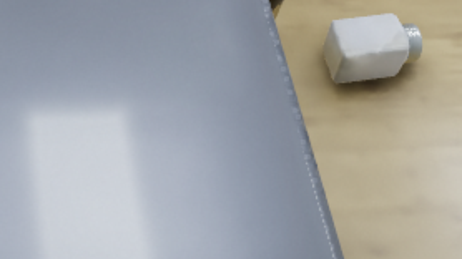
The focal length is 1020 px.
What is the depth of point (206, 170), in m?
0.42
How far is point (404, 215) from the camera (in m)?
0.72
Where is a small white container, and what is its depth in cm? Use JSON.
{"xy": [381, 48], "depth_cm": 75.1}
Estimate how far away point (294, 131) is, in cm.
44.2
